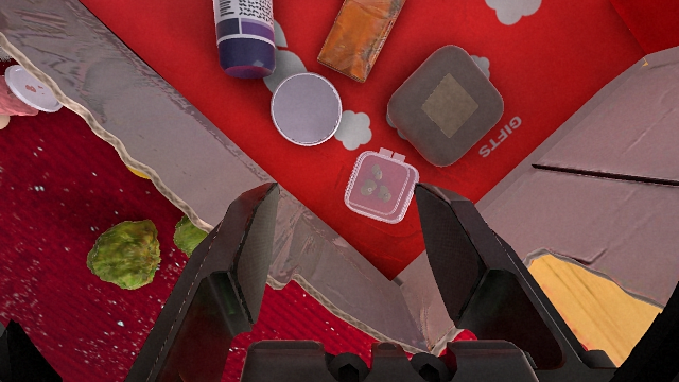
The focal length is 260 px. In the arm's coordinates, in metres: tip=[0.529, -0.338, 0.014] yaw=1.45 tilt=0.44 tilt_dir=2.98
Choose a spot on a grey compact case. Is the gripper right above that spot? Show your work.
Grey compact case: at (447, 122)
Where the gripper would land: (342, 174)
Offset right in the image ~ 0.053 m
Offset up in the image ~ 0.031 m
Image right, in the arm's axes = (cos(yaw), sin(yaw)) = (cos(1.45), sin(1.45)) = (0.121, 0.993)
Image up, in the arm's axes = (-sin(yaw), cos(yaw)) = (-0.993, 0.121)
Move = offset right * image right + offset up * image up = 0.053 * (0.121, 0.993) + 0.031 * (-0.993, 0.121) = (-0.024, 0.056) m
New position = tip + move = (0.529, -0.338) + (-0.024, 0.056) = (0.505, -0.282) m
Distance to move = sqrt((-0.024)**2 + 0.056**2) = 0.061 m
Lined up (within 0.02 m)? 0.061 >= 0.02, so no
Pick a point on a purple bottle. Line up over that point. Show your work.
Purple bottle: at (243, 31)
Where the gripper would land: (342, 174)
Offset right in the image ~ -0.049 m
Offset up in the image ~ 0.068 m
Image right, in the arm's axes = (cos(yaw), sin(yaw)) = (cos(1.45), sin(1.45)) = (0.121, 0.993)
Image up, in the arm's axes = (-sin(yaw), cos(yaw)) = (-0.993, 0.121)
Move = offset right * image right + offset up * image up = -0.049 * (0.121, 0.993) + 0.068 * (-0.993, 0.121) = (-0.073, -0.040) m
New position = tip + move = (0.529, -0.338) + (-0.073, -0.040) = (0.456, -0.378) m
Distance to move = sqrt((-0.073)**2 + (-0.040)**2) = 0.083 m
Lined up to begin with (within 0.02 m)? 0.083 >= 0.02, so no
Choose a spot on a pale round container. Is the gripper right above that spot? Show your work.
Pale round container: at (317, 119)
Where the gripper would land: (342, 174)
Offset right in the image ~ -0.015 m
Offset up in the image ~ 0.031 m
Image right, in the arm's axes = (cos(yaw), sin(yaw)) = (cos(1.45), sin(1.45)) = (0.121, 0.993)
Image up, in the arm's axes = (-sin(yaw), cos(yaw)) = (-0.993, 0.121)
Move = offset right * image right + offset up * image up = -0.015 * (0.121, 0.993) + 0.031 * (-0.993, 0.121) = (-0.033, -0.011) m
New position = tip + move = (0.529, -0.338) + (-0.033, -0.011) = (0.496, -0.349) m
Distance to move = sqrt((-0.033)**2 + (-0.011)**2) = 0.035 m
Lined up (within 0.02 m)? 0.035 >= 0.02, so no
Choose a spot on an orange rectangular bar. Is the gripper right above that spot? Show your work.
Orange rectangular bar: at (360, 39)
Where the gripper would land: (342, 174)
Offset right in the image ~ 0.007 m
Offset up in the image ~ 0.074 m
Image right, in the arm's axes = (cos(yaw), sin(yaw)) = (cos(1.45), sin(1.45)) = (0.121, 0.993)
Image up, in the arm's axes = (-sin(yaw), cos(yaw)) = (-0.993, 0.121)
Move = offset right * image right + offset up * image up = 0.007 * (0.121, 0.993) + 0.074 * (-0.993, 0.121) = (-0.073, 0.016) m
New position = tip + move = (0.529, -0.338) + (-0.073, 0.016) = (0.456, -0.322) m
Distance to move = sqrt((-0.073)**2 + 0.016**2) = 0.075 m
Lined up (within 0.02 m)? 0.075 >= 0.02, so no
